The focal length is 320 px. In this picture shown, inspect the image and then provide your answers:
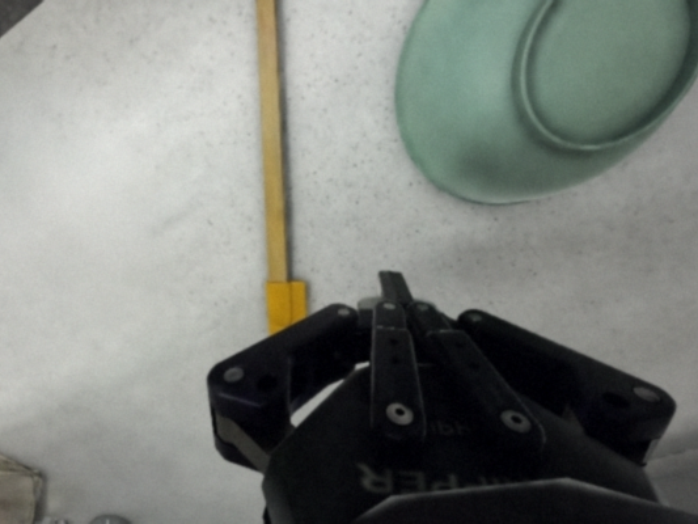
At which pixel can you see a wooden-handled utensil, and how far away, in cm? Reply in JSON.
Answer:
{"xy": [292, 303], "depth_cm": 28.6}

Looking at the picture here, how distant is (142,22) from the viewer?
0.697ft

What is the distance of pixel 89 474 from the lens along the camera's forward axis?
1.232 feet

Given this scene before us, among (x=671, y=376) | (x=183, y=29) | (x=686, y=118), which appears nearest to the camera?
(x=183, y=29)

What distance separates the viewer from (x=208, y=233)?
0.267 meters

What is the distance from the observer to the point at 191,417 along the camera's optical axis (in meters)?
0.342

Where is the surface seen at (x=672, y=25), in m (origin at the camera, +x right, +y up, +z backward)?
(0.140, 0.103, -0.152)

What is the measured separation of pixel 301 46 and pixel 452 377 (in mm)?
230

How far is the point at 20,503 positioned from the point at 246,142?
529 millimetres

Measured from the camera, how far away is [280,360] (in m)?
0.092

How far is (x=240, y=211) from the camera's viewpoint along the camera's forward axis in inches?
10.27

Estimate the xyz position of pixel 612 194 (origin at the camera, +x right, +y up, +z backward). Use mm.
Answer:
(199, 51, -261)

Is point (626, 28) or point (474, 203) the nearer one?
point (626, 28)

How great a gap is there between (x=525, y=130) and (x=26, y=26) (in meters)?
0.332

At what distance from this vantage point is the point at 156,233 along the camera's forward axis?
266 mm

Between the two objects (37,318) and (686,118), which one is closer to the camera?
(686,118)

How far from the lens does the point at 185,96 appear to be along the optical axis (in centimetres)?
22.9

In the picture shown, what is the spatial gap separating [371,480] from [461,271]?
23.9 cm
